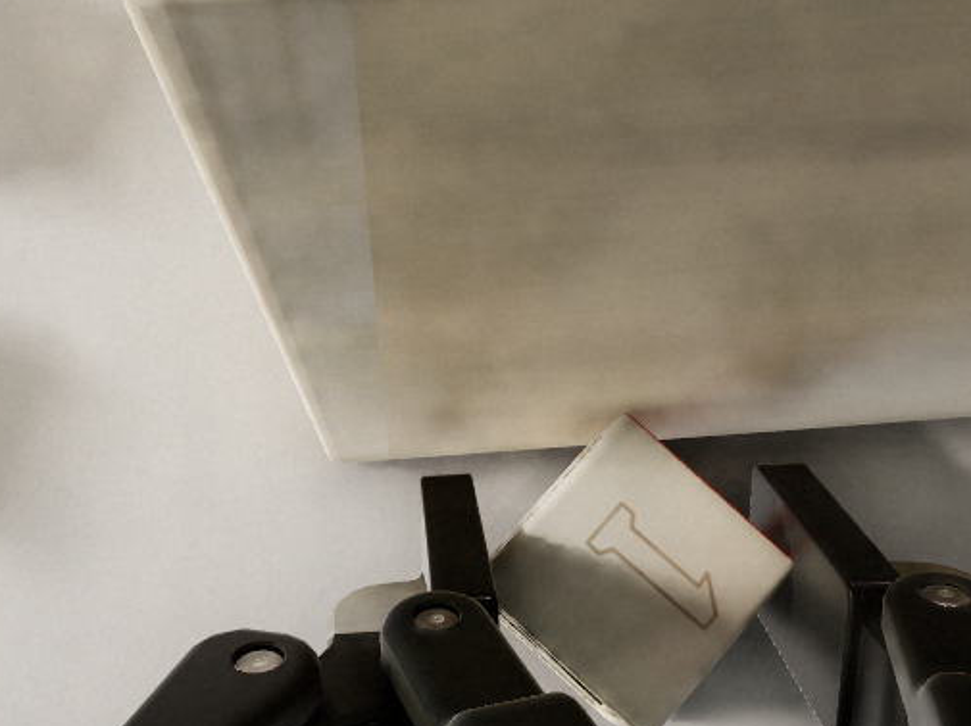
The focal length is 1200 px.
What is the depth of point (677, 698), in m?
0.15
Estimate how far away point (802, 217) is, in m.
0.08
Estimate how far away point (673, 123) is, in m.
0.07
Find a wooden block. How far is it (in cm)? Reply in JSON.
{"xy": [597, 554], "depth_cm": 15.3}
